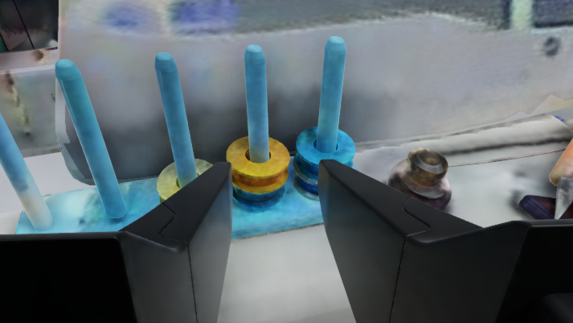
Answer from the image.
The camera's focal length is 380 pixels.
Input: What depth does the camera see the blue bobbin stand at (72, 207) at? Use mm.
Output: ~132 mm.
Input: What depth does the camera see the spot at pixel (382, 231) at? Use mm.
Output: ~71 mm.
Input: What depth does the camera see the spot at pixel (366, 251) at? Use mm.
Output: ~79 mm.
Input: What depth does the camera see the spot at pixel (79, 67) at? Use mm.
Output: ~124 mm.
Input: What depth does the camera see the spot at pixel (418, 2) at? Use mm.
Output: ~162 mm.
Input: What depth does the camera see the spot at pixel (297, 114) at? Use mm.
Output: ~148 mm.
